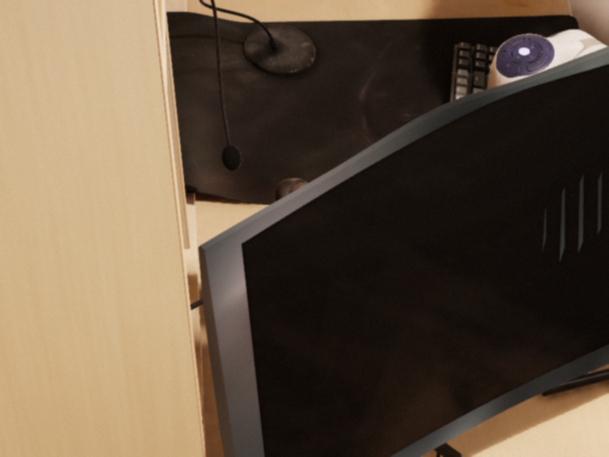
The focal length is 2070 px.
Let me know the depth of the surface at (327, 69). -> About 3.03m.
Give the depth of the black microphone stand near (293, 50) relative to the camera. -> About 3.04m.
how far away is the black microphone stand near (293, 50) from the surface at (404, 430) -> About 0.89m.
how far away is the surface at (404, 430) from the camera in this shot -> About 2.30m.
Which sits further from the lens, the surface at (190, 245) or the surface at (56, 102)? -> The surface at (190, 245).
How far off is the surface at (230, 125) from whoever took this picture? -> About 2.93m.
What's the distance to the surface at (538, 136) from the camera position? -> About 2.20m.
